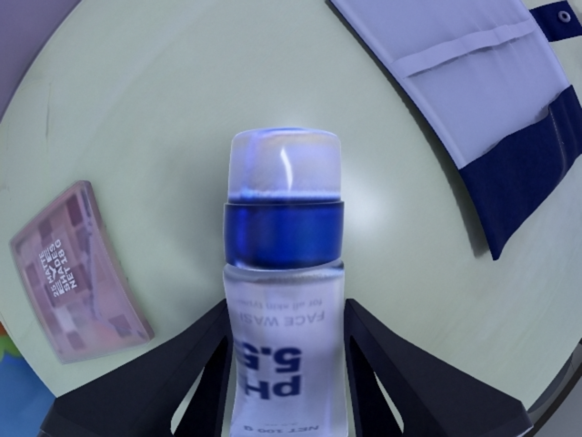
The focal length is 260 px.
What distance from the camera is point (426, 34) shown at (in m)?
0.12

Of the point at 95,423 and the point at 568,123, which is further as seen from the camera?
the point at 568,123

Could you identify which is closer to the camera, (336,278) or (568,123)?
(336,278)

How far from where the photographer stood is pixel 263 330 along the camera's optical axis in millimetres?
78

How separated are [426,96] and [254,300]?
12.9 cm

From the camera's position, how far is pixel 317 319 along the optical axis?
8.1cm

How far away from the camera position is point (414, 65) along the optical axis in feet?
0.36

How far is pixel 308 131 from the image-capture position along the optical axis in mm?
73

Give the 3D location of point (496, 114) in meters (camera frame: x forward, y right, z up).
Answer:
(0.116, 0.127, 0.065)

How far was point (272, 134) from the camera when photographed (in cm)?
7.2

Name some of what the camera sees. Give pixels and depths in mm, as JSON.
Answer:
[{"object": "pink eyeshadow palette", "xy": [62, 262], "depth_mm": 117}]

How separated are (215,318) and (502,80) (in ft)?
0.69

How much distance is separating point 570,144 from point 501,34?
0.10m

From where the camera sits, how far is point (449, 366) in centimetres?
4.4

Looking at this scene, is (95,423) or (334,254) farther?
(334,254)

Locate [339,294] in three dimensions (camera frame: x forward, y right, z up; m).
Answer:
(0.086, 0.017, -0.026)

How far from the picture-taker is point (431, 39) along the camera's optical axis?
4.53 inches

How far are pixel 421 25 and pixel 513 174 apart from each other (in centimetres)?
10.6
